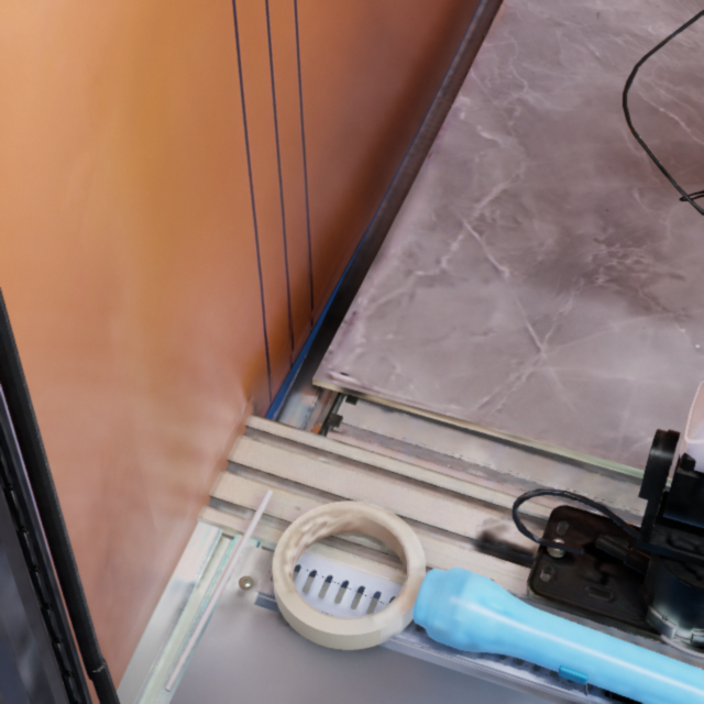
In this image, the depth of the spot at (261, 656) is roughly 105.9 cm.
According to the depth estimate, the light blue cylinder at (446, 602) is 102.9 cm from the camera.
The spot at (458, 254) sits 126.5 cm from the camera.
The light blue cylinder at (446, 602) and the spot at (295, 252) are 27.4 cm apart.
